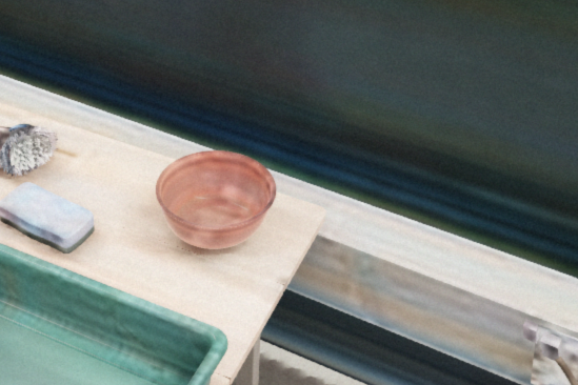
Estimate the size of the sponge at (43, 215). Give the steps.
True size ≈ 11.7 cm
Edge pixels: (4, 197), (88, 237)
Size in pixels = √((88 − 4)² + (237 − 197)²) = 93 px
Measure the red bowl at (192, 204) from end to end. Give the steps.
True size ≈ 13.4 cm
Edge pixels: (158, 199), (273, 199)
Size in pixels = 273 − 158 = 115 px
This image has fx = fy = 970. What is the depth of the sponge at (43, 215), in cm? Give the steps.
Depth = focal length × true size ÷ size in pixels = 970 × 11.7 ÷ 93 = 122.0 cm
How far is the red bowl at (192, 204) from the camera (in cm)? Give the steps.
Depth = focal length × true size ÷ size in pixels = 970 × 13.4 ÷ 115 = 113.0 cm
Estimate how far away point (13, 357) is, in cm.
102.1
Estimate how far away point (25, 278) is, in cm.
104.4
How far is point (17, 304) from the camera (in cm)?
107.4
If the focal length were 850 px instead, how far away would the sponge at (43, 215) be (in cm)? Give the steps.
Depth = focal length × true size ÷ size in pixels = 850 × 11.7 ÷ 93 = 106.9 cm
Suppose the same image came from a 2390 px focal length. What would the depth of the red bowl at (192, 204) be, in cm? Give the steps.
Depth = focal length × true size ÷ size in pixels = 2390 × 13.4 ÷ 115 = 278.5 cm
